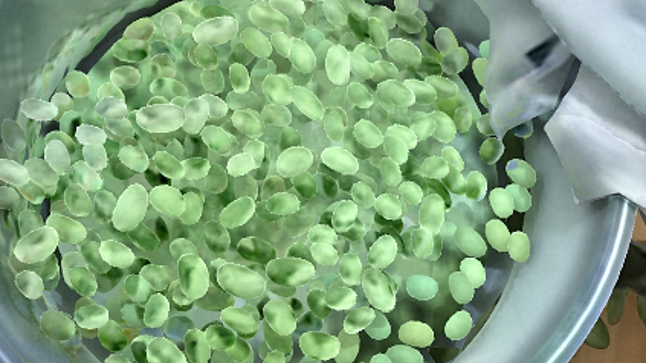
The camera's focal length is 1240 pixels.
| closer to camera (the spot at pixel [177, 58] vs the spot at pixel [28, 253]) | the spot at pixel [28, 253] |
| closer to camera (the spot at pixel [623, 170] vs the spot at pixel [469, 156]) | the spot at pixel [623, 170] |
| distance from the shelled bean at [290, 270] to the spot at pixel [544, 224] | 100mm |
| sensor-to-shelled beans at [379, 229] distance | 459mm |
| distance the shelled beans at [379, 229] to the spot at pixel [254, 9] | 101mm |
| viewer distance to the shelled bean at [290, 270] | 421mm |
